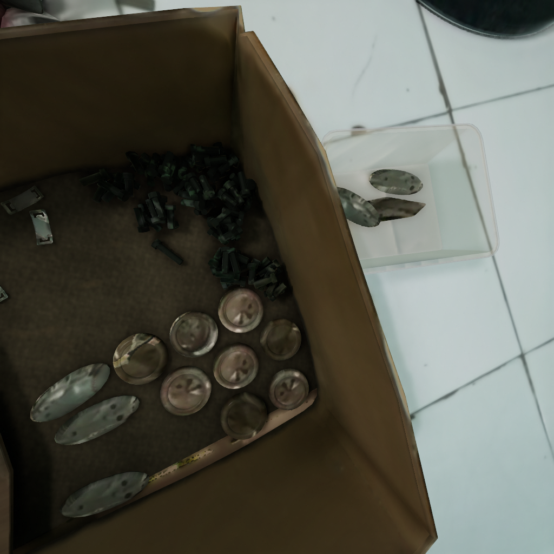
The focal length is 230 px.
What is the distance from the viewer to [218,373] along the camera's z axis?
0.687ft

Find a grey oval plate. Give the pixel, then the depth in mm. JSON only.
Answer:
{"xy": [125, 481], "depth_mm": 196}

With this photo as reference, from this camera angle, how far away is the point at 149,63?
0.396ft

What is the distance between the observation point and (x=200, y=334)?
0.680 ft

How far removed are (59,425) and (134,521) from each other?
0.325ft

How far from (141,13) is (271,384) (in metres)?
0.259

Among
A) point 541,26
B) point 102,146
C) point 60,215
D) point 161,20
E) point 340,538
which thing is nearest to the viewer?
point 161,20

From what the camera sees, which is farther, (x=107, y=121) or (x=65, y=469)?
(x=65, y=469)

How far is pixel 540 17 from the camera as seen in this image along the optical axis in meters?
0.282

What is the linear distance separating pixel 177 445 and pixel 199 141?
0.894 feet

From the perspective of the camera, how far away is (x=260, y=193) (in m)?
0.206

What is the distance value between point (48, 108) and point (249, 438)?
0.284 metres

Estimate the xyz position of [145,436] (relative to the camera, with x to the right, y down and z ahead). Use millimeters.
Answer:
(-117, 142, 203)

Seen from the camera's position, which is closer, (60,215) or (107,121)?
(107,121)

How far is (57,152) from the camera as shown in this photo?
0.167 metres

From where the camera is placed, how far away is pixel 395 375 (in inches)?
4.22

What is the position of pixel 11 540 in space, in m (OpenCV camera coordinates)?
(-0.195, 0.193, 0.167)

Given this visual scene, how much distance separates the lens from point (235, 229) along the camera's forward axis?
0.195m
